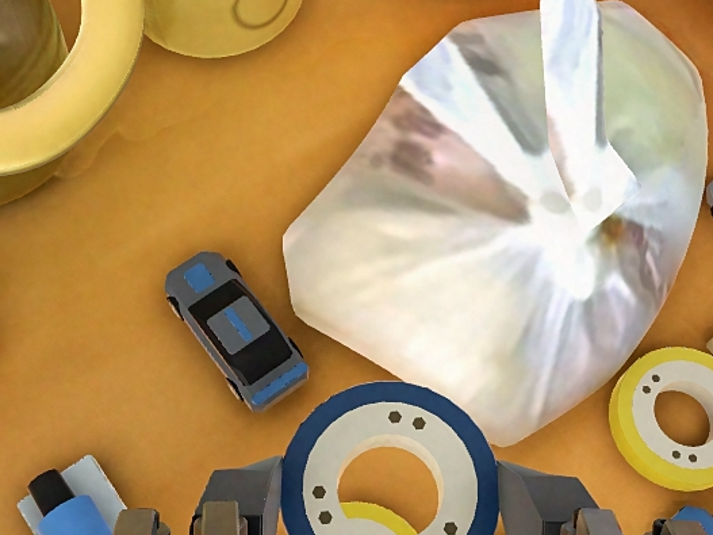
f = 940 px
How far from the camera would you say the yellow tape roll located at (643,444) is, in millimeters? 344 mm.
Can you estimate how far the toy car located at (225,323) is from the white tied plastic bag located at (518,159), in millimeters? 123 mm.
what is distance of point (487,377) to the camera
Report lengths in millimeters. 330 mm.
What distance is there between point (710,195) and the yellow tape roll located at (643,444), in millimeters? 115 mm.
